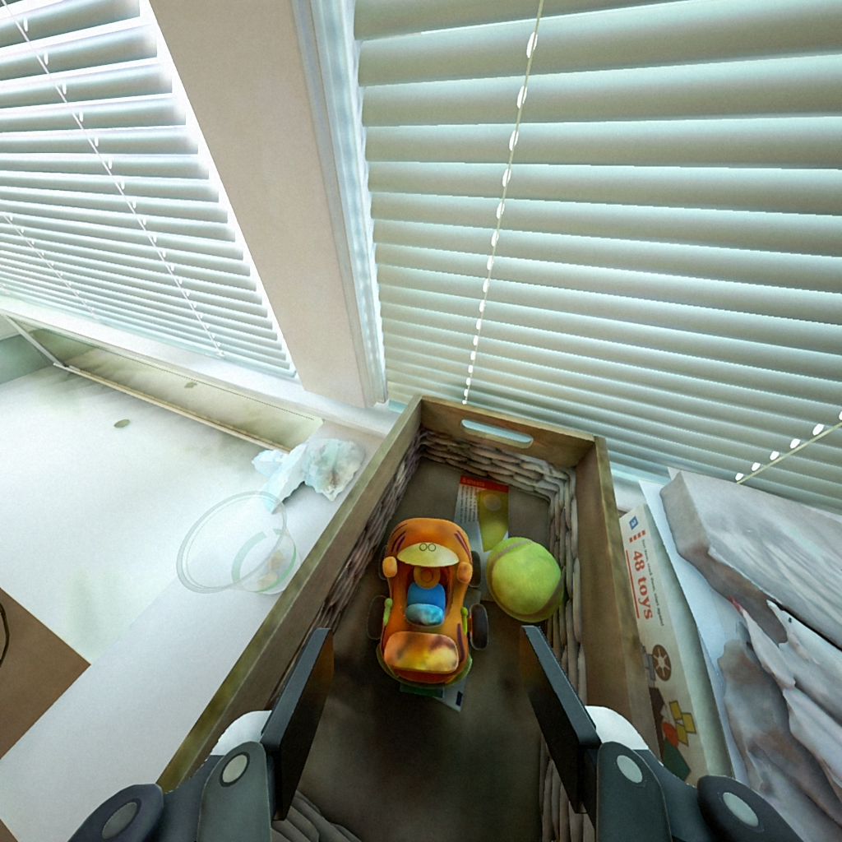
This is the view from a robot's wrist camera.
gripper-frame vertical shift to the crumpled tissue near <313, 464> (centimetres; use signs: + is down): -2.6
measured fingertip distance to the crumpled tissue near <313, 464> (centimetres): 31.5
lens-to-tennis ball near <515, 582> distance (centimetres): 19.4
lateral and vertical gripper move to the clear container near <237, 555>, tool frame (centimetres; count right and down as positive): (-21.3, 6.1)
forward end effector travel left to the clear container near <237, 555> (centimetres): 17.1
